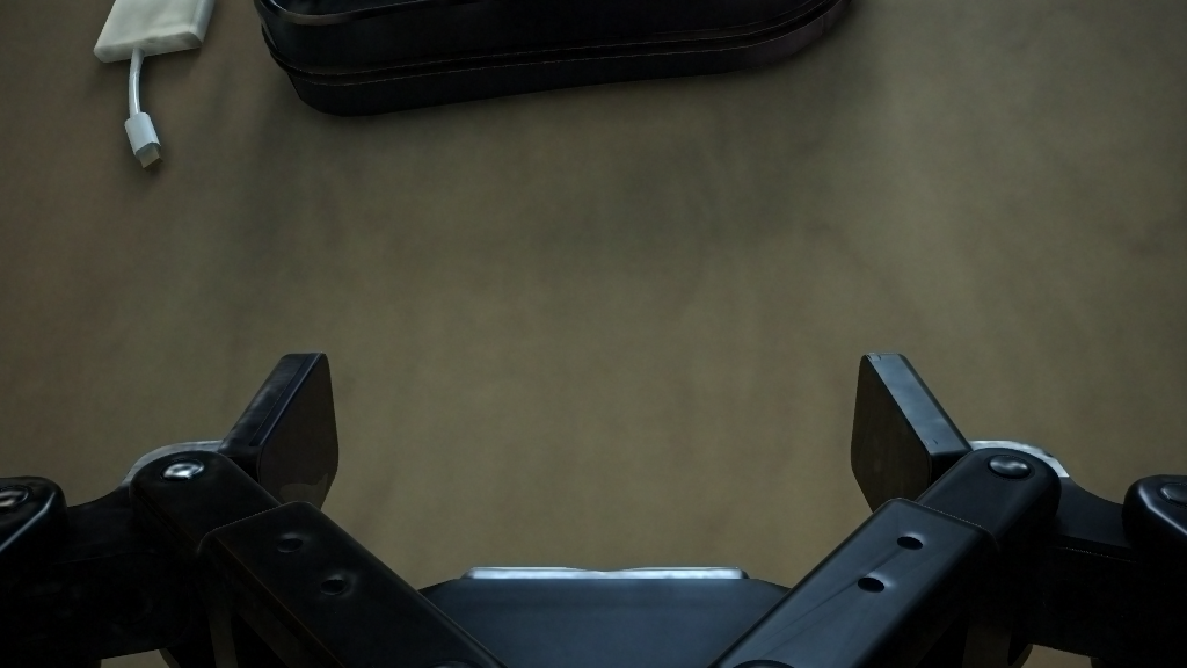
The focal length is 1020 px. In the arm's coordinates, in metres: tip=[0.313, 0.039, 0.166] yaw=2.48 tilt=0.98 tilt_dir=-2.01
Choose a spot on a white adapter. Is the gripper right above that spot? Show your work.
White adapter: pixel (122, 34)
Where the gripper would land: (713, 559)
Error right in the picture ≈ -0.257 m
Error up in the picture ≈ 0.279 m
Picture right, in the arm's axes = (cos(yaw), sin(yaw)) = (cos(2.48), sin(2.48)) = (-0.789, 0.614)
Picture up, in the arm's axes = (-sin(yaw), cos(yaw)) = (-0.614, -0.789)
Move = error right × picture right + error up × picture up = -0.257 × (-0.789, 0.614) + 0.279 × (-0.614, -0.789) = (0.031, -0.378) m
Goal = tip + move = (0.313, 0.039) + (0.031, -0.378) = (0.344, -0.339) m
Distance to move = √(0.031² + (-0.378)²) = 0.379 m
Lined up (within 0.02 m)? 0.379 ≥ 0.02, so no
